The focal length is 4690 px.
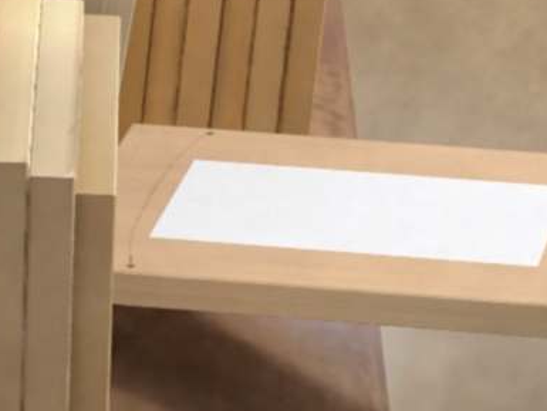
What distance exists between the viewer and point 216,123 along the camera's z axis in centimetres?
276.8

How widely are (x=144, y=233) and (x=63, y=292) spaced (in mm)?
563

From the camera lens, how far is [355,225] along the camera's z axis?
99.06 inches

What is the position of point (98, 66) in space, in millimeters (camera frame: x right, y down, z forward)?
(-77, -61, 2064)

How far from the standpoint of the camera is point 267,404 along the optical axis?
8.398 feet

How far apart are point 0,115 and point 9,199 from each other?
53 millimetres

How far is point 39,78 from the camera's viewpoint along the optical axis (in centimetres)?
202.4

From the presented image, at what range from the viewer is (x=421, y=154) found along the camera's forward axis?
8.563 ft

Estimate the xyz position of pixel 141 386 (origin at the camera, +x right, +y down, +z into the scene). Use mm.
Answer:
(-71, 97, 2516)

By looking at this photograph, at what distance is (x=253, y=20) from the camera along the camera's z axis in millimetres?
2745

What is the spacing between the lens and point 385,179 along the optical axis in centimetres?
257.5

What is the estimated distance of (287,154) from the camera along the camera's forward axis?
261.1 centimetres

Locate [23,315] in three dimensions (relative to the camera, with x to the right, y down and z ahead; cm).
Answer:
(-10.4, 4.5, 195.0)

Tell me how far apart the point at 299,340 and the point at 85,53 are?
60.6 cm

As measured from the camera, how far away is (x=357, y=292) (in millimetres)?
2437
